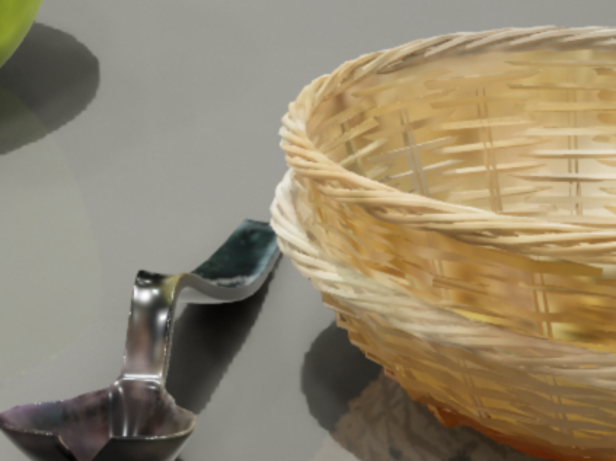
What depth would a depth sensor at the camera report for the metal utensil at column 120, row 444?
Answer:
763 mm
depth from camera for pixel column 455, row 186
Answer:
903 mm
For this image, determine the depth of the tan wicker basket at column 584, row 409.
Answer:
749 mm
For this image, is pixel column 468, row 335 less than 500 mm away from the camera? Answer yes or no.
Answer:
no
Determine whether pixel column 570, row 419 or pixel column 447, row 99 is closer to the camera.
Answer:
pixel column 570, row 419
